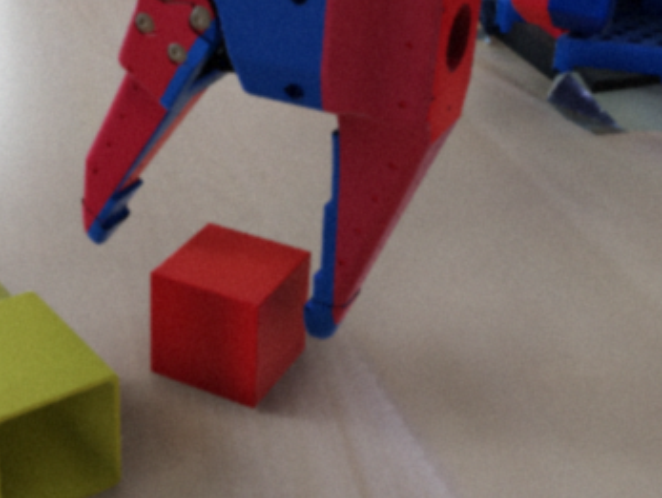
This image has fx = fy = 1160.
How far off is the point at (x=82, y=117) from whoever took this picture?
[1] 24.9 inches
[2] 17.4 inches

2

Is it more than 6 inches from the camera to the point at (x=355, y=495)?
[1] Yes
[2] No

1

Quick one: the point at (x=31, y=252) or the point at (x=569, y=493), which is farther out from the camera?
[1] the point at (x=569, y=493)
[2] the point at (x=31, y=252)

2

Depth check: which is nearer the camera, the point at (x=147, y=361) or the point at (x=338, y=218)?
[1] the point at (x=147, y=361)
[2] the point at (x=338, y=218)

2

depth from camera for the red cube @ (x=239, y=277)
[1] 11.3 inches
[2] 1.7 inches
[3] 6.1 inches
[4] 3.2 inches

1

